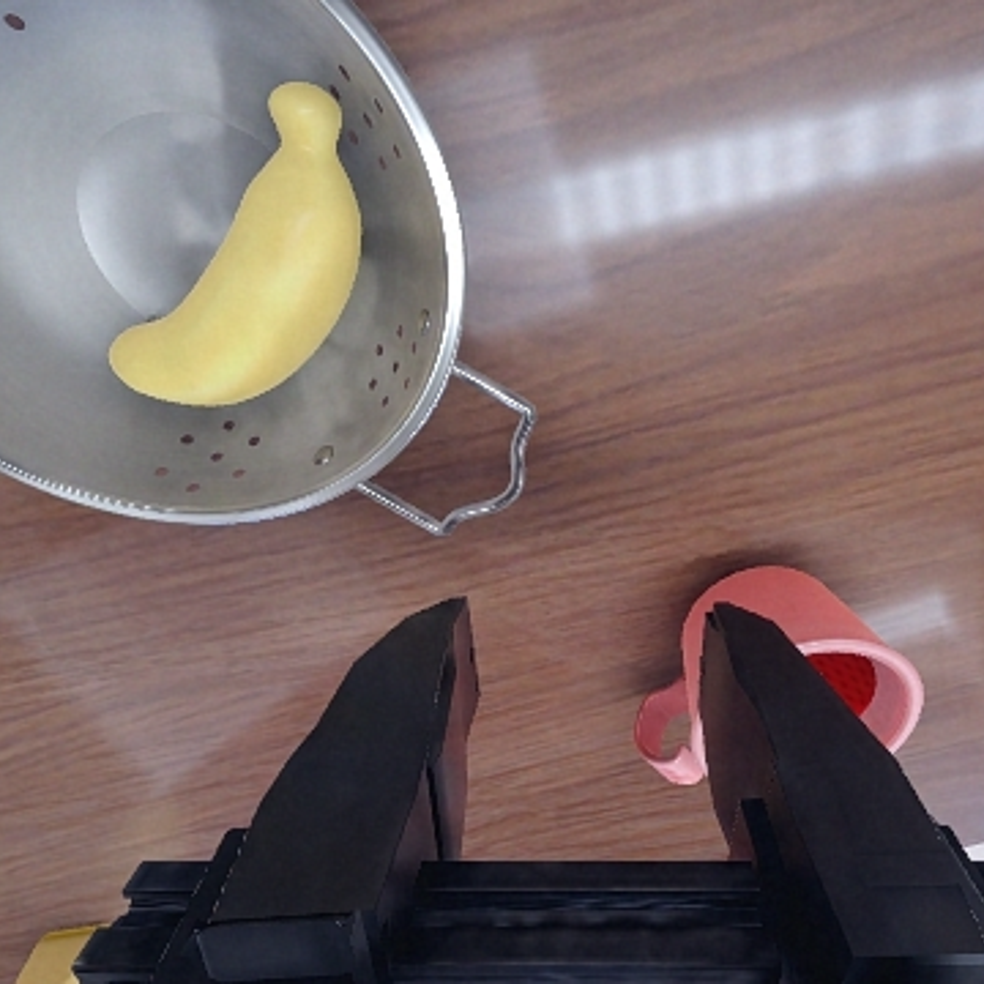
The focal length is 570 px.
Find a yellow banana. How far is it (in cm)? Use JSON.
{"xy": [228, 343], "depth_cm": 10.6}
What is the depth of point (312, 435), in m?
0.124
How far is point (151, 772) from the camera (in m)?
0.203
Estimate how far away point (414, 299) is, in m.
0.113
